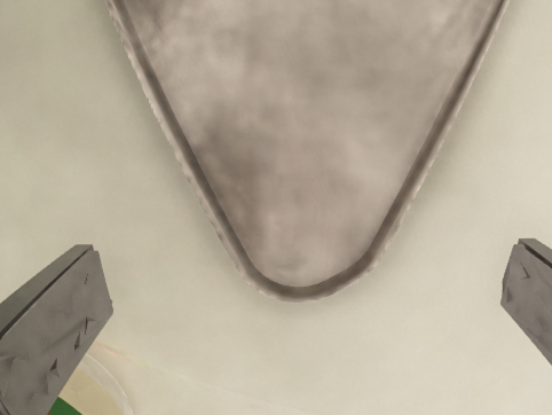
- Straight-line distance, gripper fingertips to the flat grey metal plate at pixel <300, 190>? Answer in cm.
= 4.4
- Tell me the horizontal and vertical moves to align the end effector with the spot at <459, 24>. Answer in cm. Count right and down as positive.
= [4.7, -5.9]
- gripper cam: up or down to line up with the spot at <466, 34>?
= up
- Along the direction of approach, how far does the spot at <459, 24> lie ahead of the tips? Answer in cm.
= 4.4
